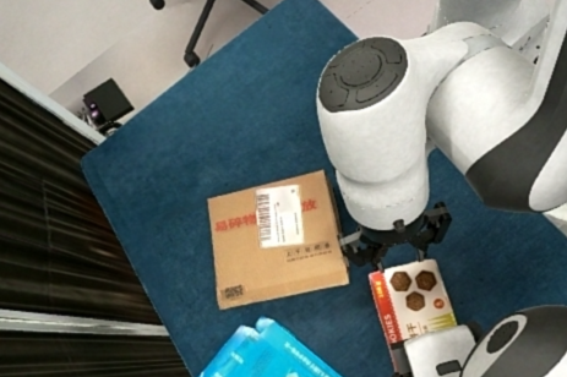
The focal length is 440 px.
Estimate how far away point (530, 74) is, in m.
0.32
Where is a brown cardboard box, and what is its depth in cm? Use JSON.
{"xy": [260, 239], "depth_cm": 68.9}
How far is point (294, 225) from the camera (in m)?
0.68
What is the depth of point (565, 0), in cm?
24.2
